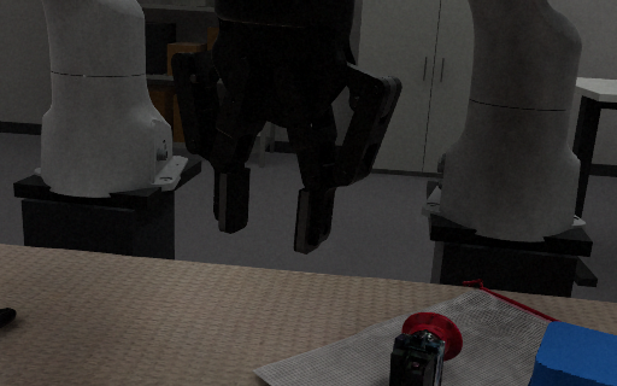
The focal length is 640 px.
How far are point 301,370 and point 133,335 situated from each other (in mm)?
132

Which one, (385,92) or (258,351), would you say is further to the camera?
(258,351)

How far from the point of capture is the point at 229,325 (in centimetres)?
48.9

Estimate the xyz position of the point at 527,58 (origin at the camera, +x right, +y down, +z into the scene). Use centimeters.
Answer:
(22.3, -13.7, 64.7)

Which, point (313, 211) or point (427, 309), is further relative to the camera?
point (427, 309)

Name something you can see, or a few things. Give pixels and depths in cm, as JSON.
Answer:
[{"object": "red push button switch", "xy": [412, 358], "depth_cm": 38.0}]

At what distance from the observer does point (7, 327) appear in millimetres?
466

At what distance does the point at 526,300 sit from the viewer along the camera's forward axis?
559 mm

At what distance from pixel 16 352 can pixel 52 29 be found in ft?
1.394

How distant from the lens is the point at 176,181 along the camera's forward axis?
824 mm

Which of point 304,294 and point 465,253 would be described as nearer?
point 304,294

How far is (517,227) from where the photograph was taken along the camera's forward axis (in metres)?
0.681

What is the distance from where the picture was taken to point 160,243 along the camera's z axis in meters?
0.848

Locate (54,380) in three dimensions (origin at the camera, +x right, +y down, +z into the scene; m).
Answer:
(-0.161, 0.119, 0.404)

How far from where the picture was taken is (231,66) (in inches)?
13.49

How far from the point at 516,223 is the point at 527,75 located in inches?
6.15

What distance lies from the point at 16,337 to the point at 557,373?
0.360m

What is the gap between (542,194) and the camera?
26.86 inches
